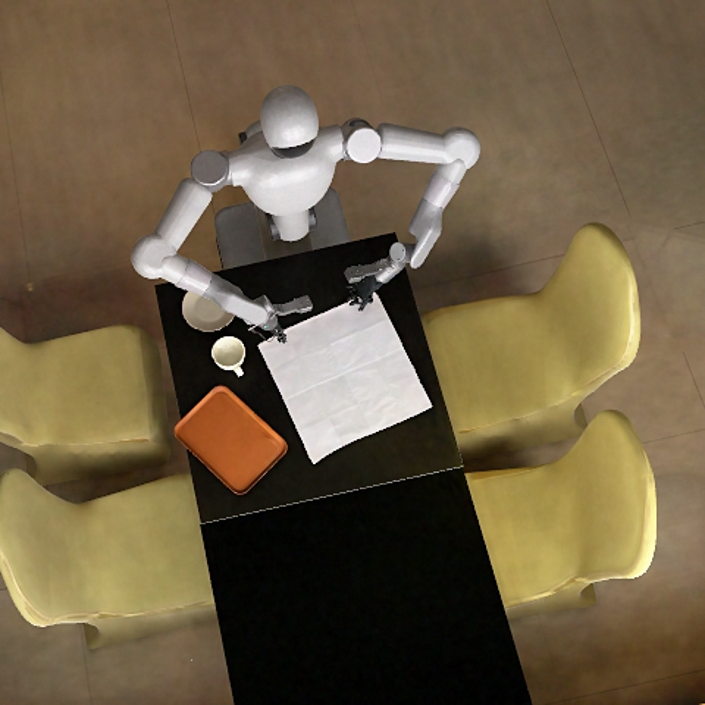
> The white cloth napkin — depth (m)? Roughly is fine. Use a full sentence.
The distance from the camera to the white cloth napkin is 3.4 metres.
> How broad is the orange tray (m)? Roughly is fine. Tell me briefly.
Width-wise, the orange tray comes in at 0.3 metres.
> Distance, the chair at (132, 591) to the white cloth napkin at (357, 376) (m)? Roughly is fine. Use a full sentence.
The actual distance between the chair at (132, 591) and the white cloth napkin at (357, 376) is close to 1.0 metres.
